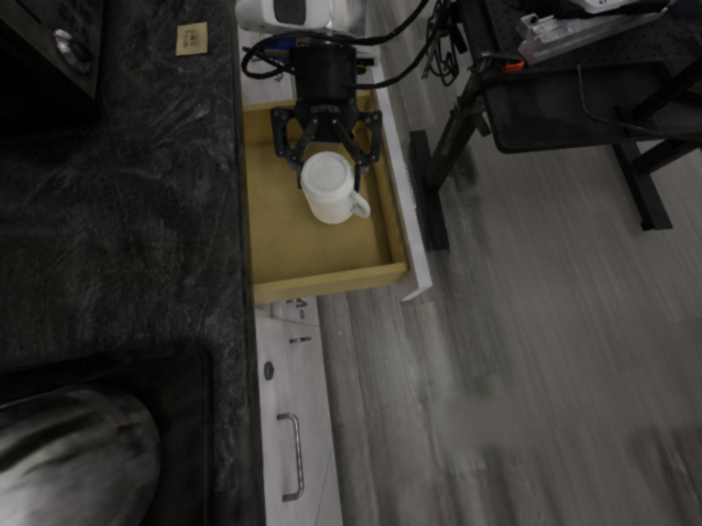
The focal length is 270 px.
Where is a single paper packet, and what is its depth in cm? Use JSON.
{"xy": [196, 39], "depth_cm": 40.9}
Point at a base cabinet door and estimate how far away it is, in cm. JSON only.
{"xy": [326, 518], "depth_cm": 64.3}
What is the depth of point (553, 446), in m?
1.026
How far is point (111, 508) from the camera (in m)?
0.201
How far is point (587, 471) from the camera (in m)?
1.003
